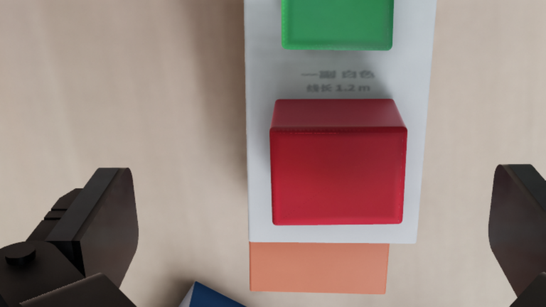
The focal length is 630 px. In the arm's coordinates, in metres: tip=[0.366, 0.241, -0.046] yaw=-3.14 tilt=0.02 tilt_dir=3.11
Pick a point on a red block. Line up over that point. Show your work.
Red block: at (356, 170)
Spot straight below the gripper: (307, 155)
Offset right in the picture ≈ 0.014 m
Offset up in the picture ≈ -0.005 m
Picture right, in the arm's axes = (cos(yaw), sin(yaw)) = (cos(-3.14), sin(-3.14)) = (-1.000, -0.002)
Picture up, in the arm's axes = (-sin(yaw), cos(yaw)) = (0.002, -1.000)
Move = offset right * picture right + offset up * picture up = 0.014 * (-1.000, -0.002) + (-0.005) * (0.002, -1.000) = (-0.014, 0.005) m
Target = tip + move = (0.366, 0.241) + (-0.014, 0.005) = (0.352, 0.246) m
Length of the move = sqrt((-0.014)^2 + 0.005^2) = 0.015 m
Lined up already (within 0.02 m)? 0.015 < 0.02, so yes
